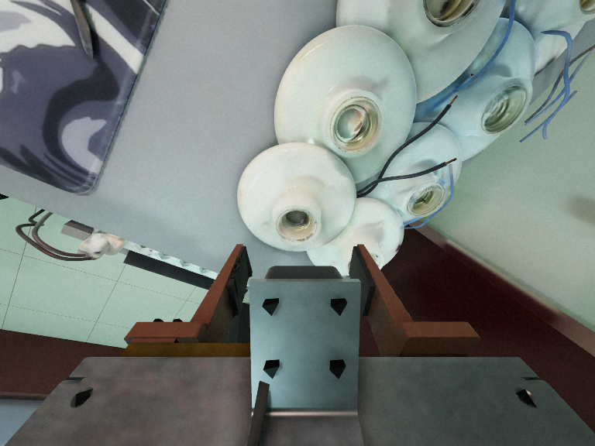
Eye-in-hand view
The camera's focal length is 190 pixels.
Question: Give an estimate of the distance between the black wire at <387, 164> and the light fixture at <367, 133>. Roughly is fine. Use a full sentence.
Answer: Between the black wire at <387, 164> and the light fixture at <367, 133>, the distance is 2 inches.

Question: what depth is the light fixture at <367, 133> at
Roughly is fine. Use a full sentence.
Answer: The light fixture at <367, 133> is at a depth of 7 inches.

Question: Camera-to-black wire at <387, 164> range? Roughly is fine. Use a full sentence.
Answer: From the viewpoint of this photo, the black wire at <387, 164> is 8 inches away.

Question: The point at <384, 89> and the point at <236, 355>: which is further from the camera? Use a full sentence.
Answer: Seen from the camera, of the point at <384, 89> and the point at <236, 355> the further one is the point at <384, 89>.

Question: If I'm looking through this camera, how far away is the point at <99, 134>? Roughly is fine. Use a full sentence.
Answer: The camera is separated from the point at <99, 134> by 7 inches.

